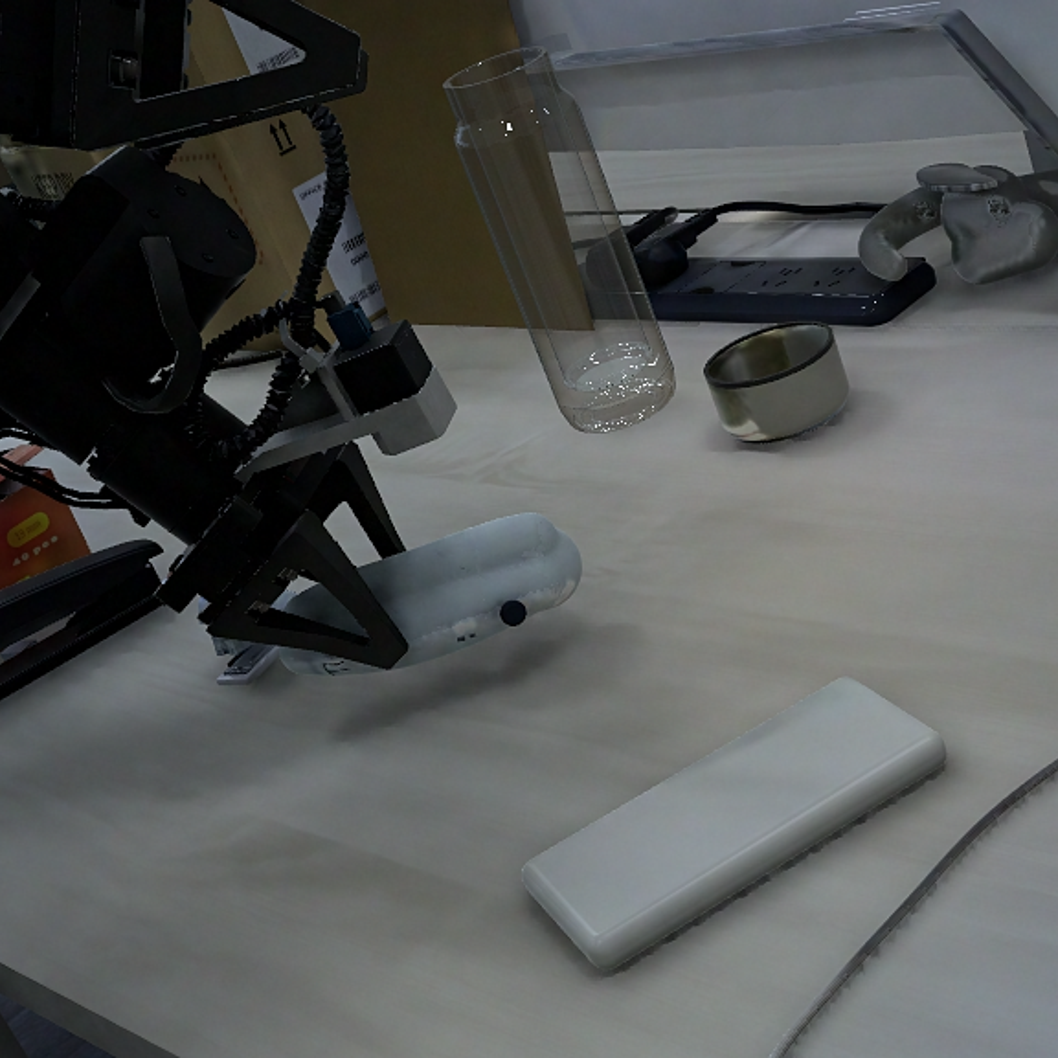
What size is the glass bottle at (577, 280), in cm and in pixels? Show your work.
Physical size: about 21.1 cm
Edge pixels: (490, 58), (634, 423)
Size in the image = sqrt((634 - 490)^2 + (423 - 58)^2) = 392 px
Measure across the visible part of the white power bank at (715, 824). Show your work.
Physical size: about 14.8 cm
Edge pixels: (557, 923), (901, 710)
Size in the image = sqrt((901 - 557)^2 + (923 - 710)^2) = 405 px
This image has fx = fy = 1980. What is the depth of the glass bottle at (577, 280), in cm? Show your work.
Depth = focal length * physical size / size in the image = 1980 * 21.1 / 392 = 106.6 cm
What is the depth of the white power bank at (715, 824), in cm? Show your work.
Depth = focal length * physical size / size in the image = 1980 * 14.8 / 405 = 72.4 cm
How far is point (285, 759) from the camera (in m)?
0.882
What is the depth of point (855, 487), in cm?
94.7
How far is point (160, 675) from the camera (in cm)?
100.3
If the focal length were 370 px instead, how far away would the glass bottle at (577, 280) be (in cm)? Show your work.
Depth = focal length * physical size / size in the image = 370 * 21.1 / 392 = 19.9 cm
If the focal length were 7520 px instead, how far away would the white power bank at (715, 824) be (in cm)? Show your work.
Depth = focal length * physical size / size in the image = 7520 * 14.8 / 405 = 274.8 cm
